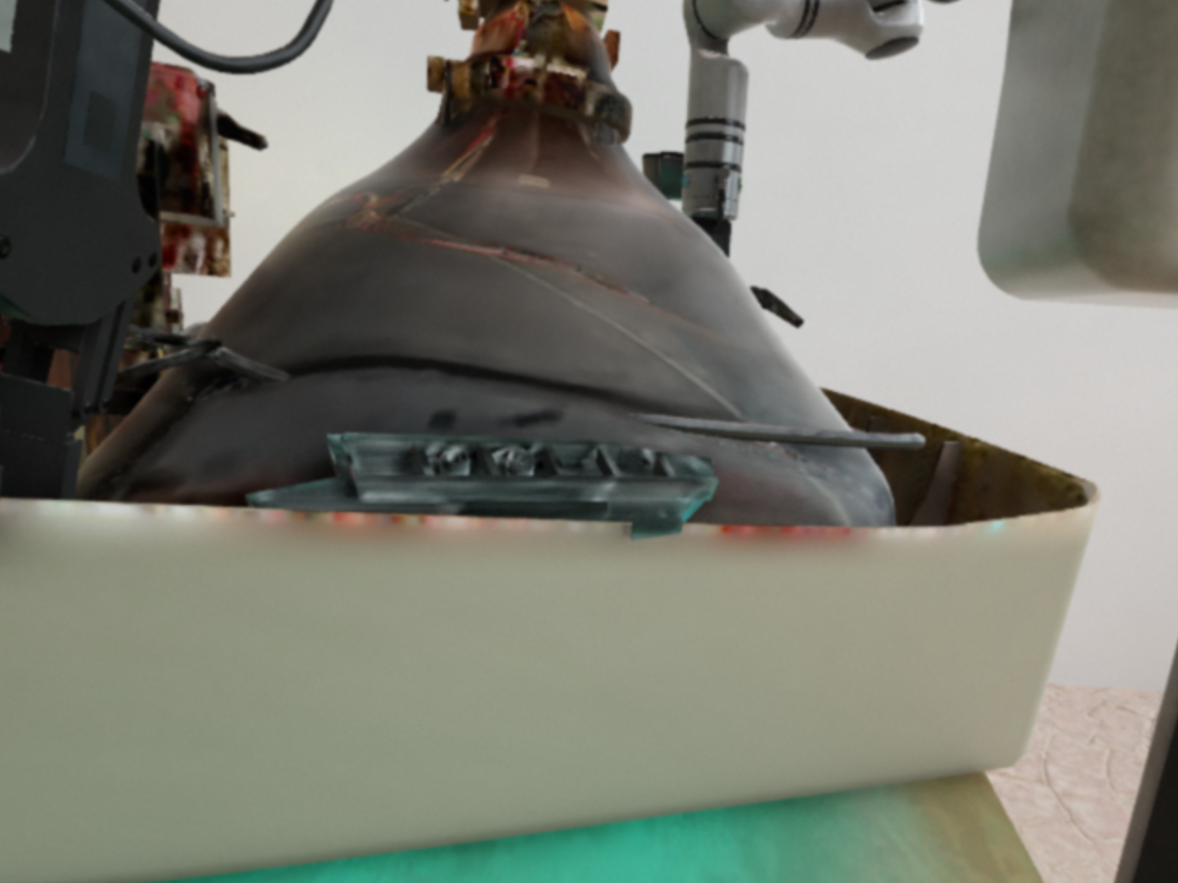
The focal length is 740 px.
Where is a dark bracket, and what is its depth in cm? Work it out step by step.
Position in the image: (537, 481)
Edge pixels: (332, 465), (713, 497)
Span in the image = √((713 - 332)² + (497 - 465)²) = 382 px
Real span ≈ 11.3 cm
Distance = focal length × real span / span in the image = 740 × 11.3 / 382 = 21.9 cm
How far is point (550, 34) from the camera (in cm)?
35.6
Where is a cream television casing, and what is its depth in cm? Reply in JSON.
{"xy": [910, 546], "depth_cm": 24.7}
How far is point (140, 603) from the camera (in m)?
0.188
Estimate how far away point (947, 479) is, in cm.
35.2
